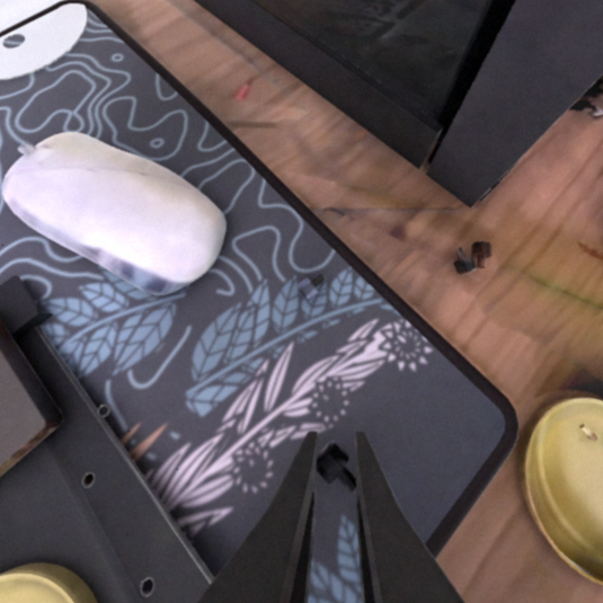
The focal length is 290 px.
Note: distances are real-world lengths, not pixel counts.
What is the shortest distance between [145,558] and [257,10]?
0.920 ft

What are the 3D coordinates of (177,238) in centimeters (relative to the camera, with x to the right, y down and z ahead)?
(-5.7, -3.4, 14.6)

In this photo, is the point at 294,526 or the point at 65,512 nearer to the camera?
the point at 294,526

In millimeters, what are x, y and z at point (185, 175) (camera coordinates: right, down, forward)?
(-68, -81, 177)

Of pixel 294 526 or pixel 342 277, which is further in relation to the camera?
pixel 342 277

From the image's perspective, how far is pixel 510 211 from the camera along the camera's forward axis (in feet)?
0.50

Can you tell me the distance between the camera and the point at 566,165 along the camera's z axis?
151mm

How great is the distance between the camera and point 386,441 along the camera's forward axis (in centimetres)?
14.5

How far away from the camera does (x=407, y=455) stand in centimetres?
14.3

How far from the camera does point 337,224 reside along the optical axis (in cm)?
16.5

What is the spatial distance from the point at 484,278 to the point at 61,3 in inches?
14.21

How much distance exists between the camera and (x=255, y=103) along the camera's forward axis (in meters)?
0.18

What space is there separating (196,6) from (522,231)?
29.1 cm

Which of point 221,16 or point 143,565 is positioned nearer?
point 143,565

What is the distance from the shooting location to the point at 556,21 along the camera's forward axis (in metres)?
0.06

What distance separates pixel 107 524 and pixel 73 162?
0.15m

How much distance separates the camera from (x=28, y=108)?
0.647ft
